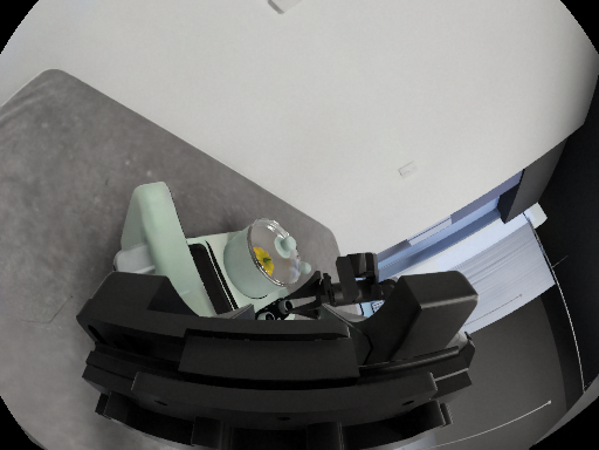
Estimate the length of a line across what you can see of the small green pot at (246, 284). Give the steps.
True size ≈ 14.1 cm
Edges: (232, 239), (269, 294)
Size in the image = √((269 − 232)² + (294 − 239)²) = 66 px
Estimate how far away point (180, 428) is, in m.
0.030
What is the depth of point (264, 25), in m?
0.415
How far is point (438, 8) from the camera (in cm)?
38.3
